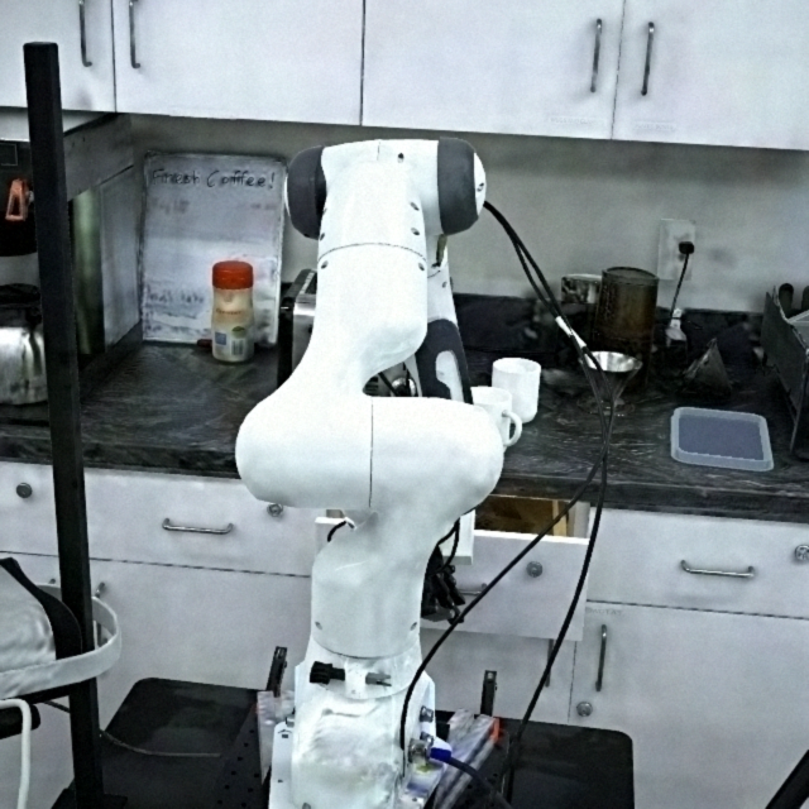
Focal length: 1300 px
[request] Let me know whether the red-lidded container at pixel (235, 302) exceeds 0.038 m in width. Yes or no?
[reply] yes
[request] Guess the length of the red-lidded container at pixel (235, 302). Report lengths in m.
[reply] 0.18 m
